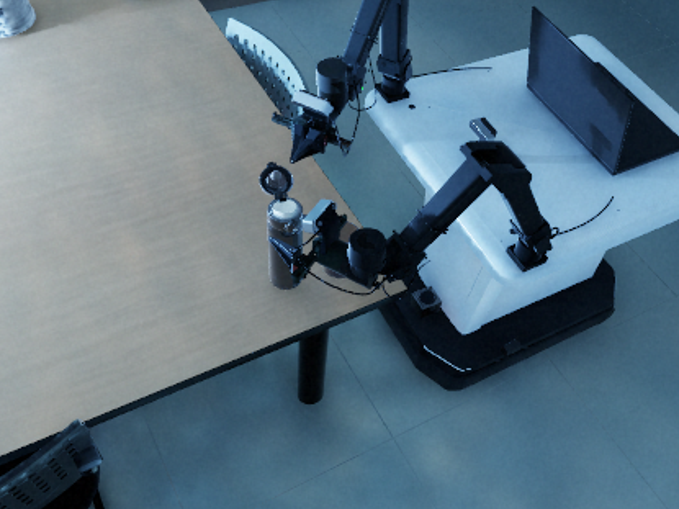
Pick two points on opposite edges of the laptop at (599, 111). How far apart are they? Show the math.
Actual size ≈ 43.3 cm
Edges: (528, 46), (652, 161)
Size in pixels = √((652 - 528)² + (161 - 46)²) = 169 px
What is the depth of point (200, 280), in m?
1.410
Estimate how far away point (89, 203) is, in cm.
149.2
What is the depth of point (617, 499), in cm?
204.3
